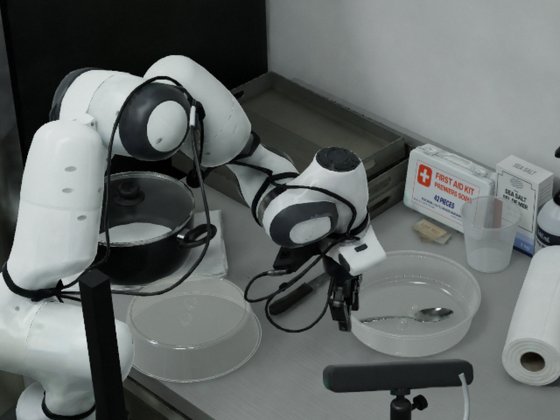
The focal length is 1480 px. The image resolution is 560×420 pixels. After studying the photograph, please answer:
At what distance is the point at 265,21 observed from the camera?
320.7 centimetres

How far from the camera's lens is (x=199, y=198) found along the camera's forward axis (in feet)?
9.99

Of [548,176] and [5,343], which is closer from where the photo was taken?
[5,343]

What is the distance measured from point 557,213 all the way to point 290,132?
2.154 feet

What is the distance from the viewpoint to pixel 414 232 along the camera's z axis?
291.7 cm

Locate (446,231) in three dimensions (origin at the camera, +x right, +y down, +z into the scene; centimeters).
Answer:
(32.8, 4.2, 291.5)

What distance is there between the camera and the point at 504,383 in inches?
99.93

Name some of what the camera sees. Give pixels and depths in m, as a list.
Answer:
- white paper towel roll [538,297]: 2.568 m
- clear plastic cup [494,244]: 2.749 m

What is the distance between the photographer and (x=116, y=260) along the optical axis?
274.0 centimetres

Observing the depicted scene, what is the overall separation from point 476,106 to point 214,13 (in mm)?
595

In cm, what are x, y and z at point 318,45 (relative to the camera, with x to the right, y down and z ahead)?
(8.1, -34.8, 314.3)

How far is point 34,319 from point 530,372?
935 millimetres

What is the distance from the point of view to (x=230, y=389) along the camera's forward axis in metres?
2.55

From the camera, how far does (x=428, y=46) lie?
290.3 centimetres

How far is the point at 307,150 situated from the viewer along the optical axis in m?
3.04

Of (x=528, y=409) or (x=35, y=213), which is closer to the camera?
(x=35, y=213)

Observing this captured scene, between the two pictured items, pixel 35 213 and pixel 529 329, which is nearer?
pixel 35 213

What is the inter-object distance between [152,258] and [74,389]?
782mm
